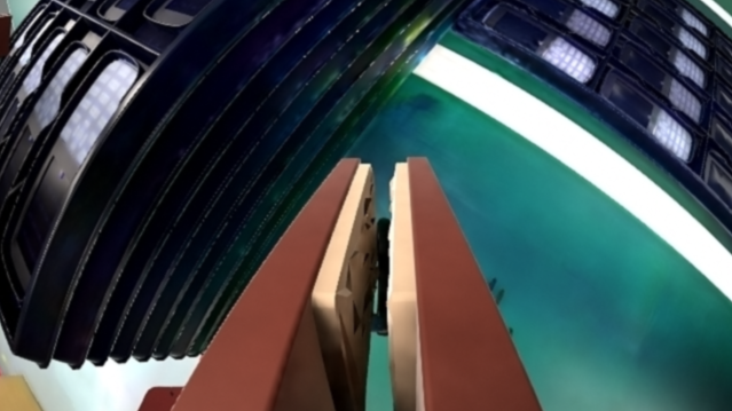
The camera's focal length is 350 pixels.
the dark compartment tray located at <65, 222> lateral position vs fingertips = 124 mm left.
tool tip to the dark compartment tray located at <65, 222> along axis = 18 mm.
